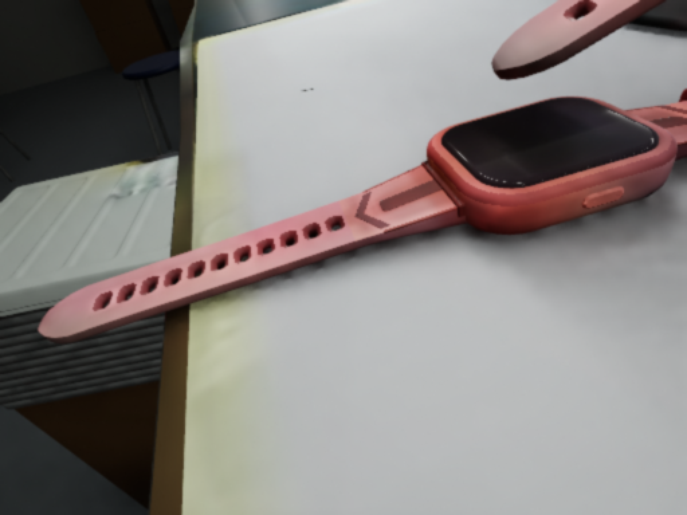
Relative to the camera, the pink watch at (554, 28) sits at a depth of 8.1 centimeters.
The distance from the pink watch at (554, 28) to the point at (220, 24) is 42.6 centimeters.
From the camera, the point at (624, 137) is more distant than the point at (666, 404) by 3.2 centimeters.
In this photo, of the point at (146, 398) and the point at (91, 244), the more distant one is the point at (146, 398).
